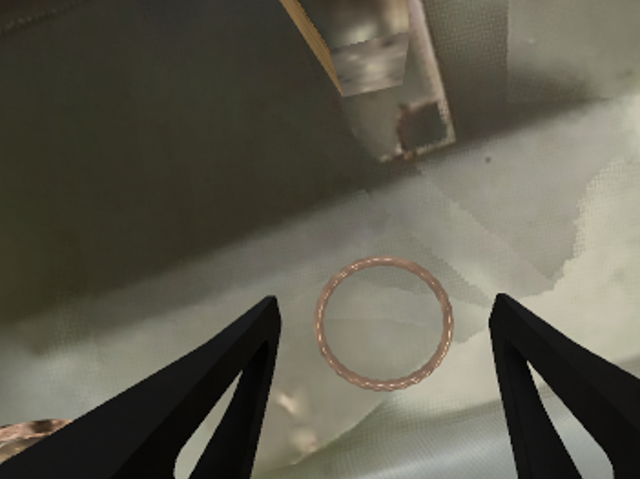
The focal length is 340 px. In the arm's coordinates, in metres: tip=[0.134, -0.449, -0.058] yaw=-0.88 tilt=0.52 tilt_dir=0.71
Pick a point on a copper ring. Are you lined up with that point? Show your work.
Copper ring: pixel (416, 268)
Going straight down, the gripper lands at: (384, 293)
Offset right in the picture ≈ 0.012 m
Offset up in the picture ≈ 0.012 m
Picture right, in the arm's axes = (cos(yaw), sin(yaw)) = (cos(-0.88), sin(-0.88)) = (0.637, -0.771)
Picture up, in the arm's axes = (-sin(yaw), cos(yaw)) = (0.771, 0.637)
Move = offset right × picture right + offset up × picture up = 0.012 × (0.637, -0.771) + 0.012 × (0.771, 0.637) = (0.017, -0.002) m
Goal = tip + move = (0.134, -0.449) + (0.017, -0.002) = (0.151, -0.451) m
Length of the move = √(0.017² + (-0.002)²) = 0.017 m
Lined up (within 0.02 m)? 0.017 < 0.02, so yes
